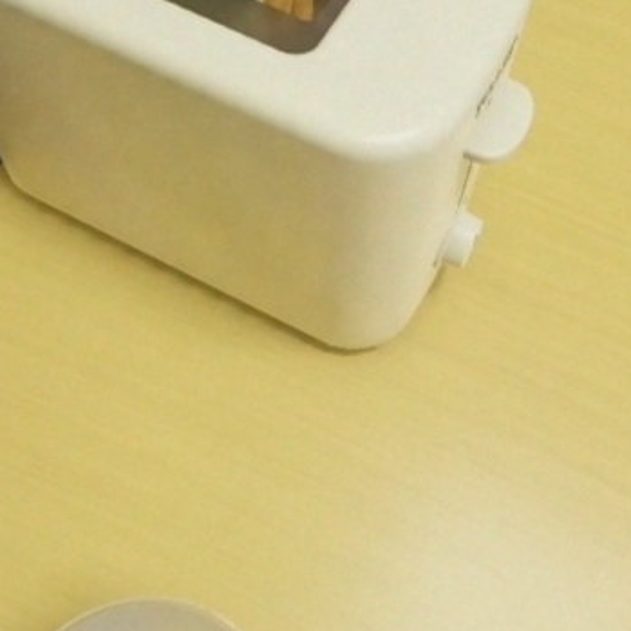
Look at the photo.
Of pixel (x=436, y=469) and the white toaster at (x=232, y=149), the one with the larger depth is pixel (x=436, y=469).
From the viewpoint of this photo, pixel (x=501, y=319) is 0.414 m away.
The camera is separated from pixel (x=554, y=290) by 0.422 m.
